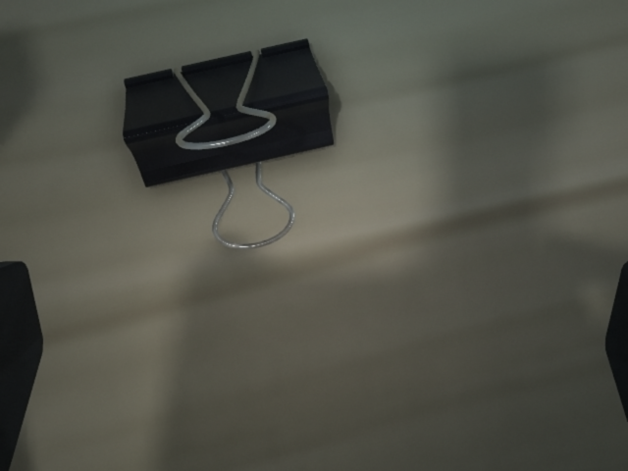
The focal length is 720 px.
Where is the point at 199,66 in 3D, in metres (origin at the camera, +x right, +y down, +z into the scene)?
(-0.030, -0.045, 0.188)

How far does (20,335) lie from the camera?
0.301 ft

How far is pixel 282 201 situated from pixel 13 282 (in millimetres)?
100

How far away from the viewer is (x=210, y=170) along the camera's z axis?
18.3 cm

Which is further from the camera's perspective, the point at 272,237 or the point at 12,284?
the point at 272,237

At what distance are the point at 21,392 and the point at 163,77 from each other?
114mm

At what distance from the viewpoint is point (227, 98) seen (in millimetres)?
175

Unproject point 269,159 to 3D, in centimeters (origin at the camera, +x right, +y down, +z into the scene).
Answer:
(-1.2, -2.0, 18.5)

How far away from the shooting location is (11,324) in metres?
0.089

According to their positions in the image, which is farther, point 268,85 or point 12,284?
point 268,85

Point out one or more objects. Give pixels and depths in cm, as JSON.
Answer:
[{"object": "black binder clip", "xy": [170, 107], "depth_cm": 17.6}]

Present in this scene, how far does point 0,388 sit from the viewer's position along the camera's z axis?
0.086 m

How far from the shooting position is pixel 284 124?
0.178m

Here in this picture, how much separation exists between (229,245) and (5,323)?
0.096 meters

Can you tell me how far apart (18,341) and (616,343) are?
78mm

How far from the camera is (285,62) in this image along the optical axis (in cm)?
18.6

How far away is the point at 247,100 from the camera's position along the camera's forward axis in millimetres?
172

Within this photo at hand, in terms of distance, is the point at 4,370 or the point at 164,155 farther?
the point at 164,155
